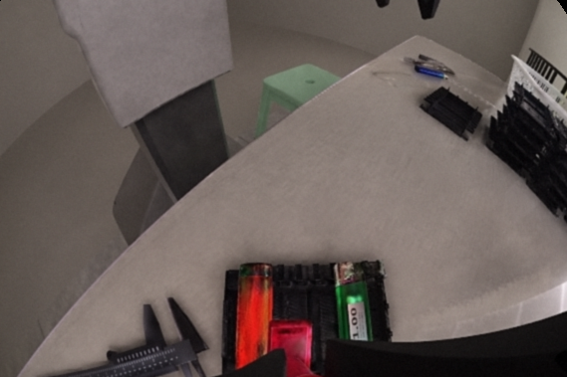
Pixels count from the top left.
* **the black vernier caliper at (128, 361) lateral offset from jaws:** 12.0 centimeters left
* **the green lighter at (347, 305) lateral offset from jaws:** 3.4 centimeters right
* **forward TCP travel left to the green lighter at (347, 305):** 7.8 centimeters
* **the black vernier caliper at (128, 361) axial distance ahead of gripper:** 7.7 centimeters
